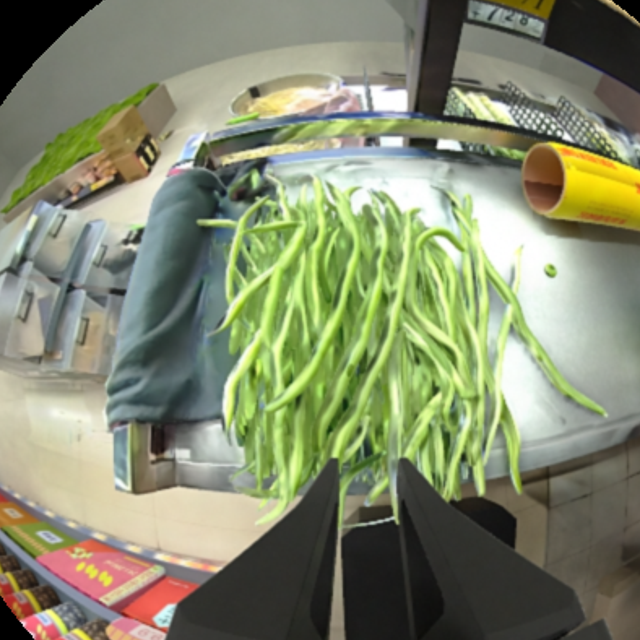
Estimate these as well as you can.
The estimated distance from the surface at x=376, y=330 to the surface at x=437, y=439 is 9.0 cm.
In the real scene, the surface at x=278, y=333 and the surface at x=127, y=379 are separated by 12.8 cm, point to point.
Behind the surface at x=411, y=566, at a greater camera distance, sits the surface at x=127, y=379, by 13.0 cm.
Of the two, the surface at x=437, y=439 and the surface at x=445, y=231, the farther is the surface at x=445, y=231.
The distance from the camera to the surface at x=376, y=330 is 21.3 cm.
Measured from the camera, the closer of the surface at x=496, y=280 and the surface at x=278, y=333 is the surface at x=278, y=333.
